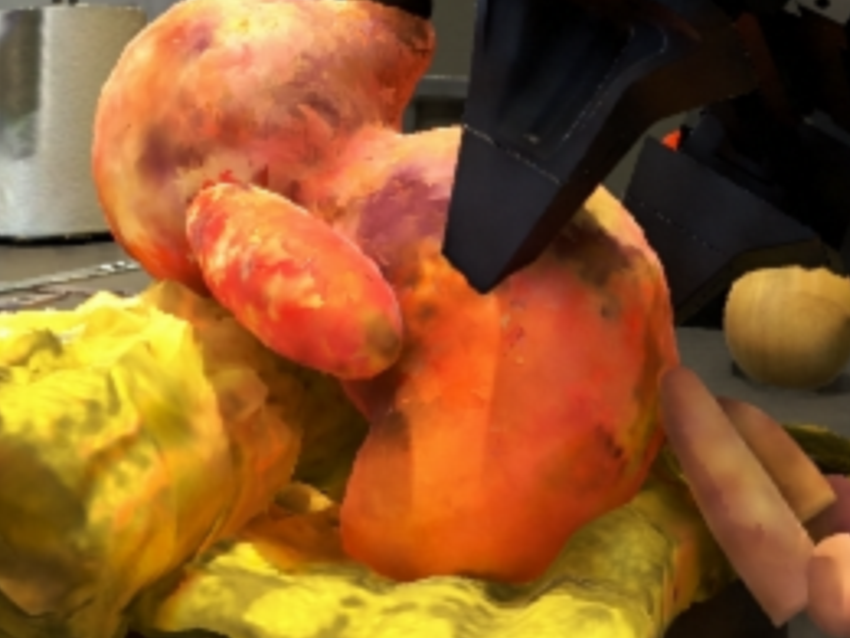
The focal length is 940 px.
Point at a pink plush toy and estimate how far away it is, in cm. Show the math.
Location: (286, 93)
Opposite edges: (340, 517), (640, 226)
Size in the image = sqrt((640 - 340)**2 + (517 - 226)**2) = 418 px
Actual size ~ 9.0 cm
Distance from the camera = focal length * actual size / size in the image = 940 * 9.0 / 418 = 20.2 cm
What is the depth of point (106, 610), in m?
0.165
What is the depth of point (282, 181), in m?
0.204
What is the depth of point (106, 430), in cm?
16.6
